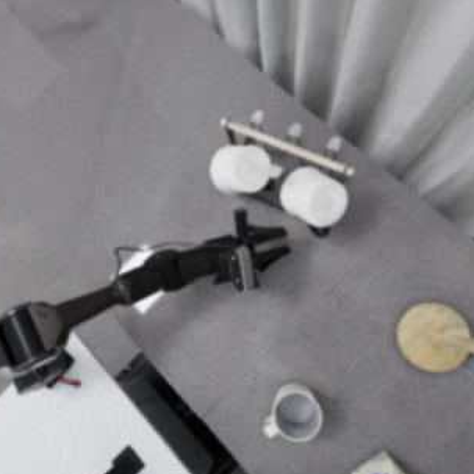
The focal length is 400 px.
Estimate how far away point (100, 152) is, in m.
0.951
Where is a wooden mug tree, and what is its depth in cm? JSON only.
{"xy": [443, 343], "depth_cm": 67.6}
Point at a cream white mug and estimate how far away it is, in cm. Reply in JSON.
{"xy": [299, 420], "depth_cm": 76.7}
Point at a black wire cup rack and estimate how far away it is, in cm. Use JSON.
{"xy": [335, 140], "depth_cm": 69.0}
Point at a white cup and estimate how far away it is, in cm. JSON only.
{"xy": [301, 199], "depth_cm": 68.8}
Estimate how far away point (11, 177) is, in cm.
98.5
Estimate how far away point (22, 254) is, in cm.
189.7
